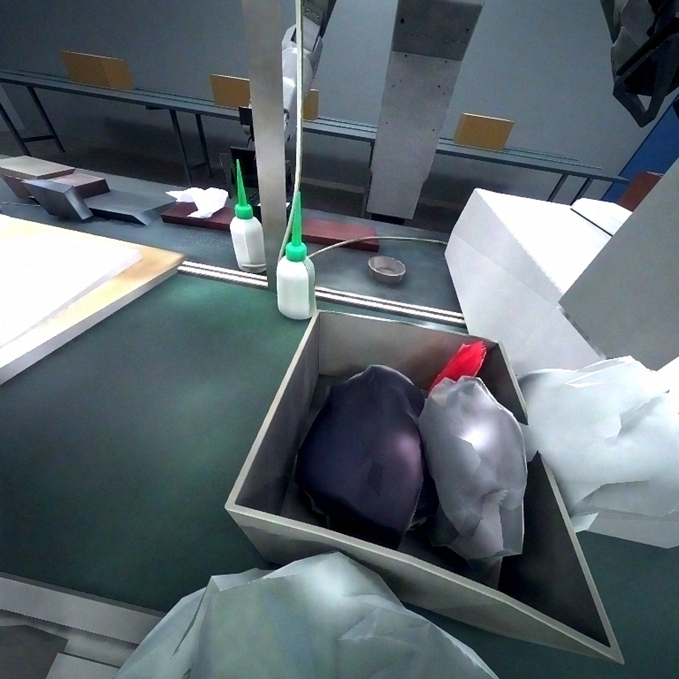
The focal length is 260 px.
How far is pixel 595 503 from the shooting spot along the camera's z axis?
0.156m

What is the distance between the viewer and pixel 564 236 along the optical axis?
1.237ft

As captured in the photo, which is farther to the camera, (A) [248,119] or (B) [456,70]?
(B) [456,70]

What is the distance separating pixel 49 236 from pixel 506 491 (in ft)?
2.492

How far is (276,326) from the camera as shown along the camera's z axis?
40.8 cm

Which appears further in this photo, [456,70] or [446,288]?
[456,70]

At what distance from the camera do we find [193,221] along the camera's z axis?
1.998ft

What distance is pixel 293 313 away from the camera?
1.350 feet

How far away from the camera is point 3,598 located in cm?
17.4

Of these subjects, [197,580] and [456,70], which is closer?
[197,580]

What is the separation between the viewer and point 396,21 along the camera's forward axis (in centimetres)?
60.8

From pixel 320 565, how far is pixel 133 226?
0.743 meters

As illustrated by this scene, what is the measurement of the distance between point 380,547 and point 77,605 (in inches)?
8.39

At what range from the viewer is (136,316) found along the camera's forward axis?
0.391m

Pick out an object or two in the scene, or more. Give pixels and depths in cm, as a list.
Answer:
- white tissue [212,200]: 61.6 cm
- grey metal post [269,114]: 29.9 cm
- squeeze bottle [289,297]: 39.0 cm
- metal rail [335,297]: 47.0 cm

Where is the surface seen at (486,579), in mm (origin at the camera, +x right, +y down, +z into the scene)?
(99, 161, 176)

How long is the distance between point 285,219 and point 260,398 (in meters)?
0.248

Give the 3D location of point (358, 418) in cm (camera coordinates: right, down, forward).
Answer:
(1.6, 6.6, 21.8)
